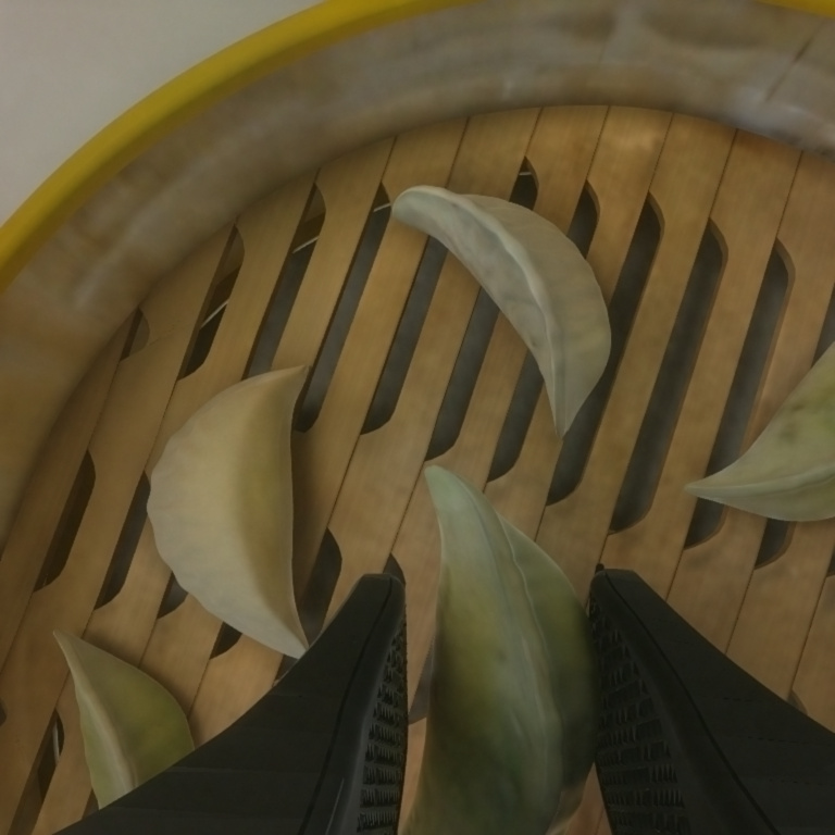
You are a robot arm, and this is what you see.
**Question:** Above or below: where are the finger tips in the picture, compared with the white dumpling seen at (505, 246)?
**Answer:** Below

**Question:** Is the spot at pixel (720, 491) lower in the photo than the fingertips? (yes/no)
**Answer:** No

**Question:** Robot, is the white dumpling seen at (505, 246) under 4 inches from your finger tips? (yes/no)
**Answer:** Yes

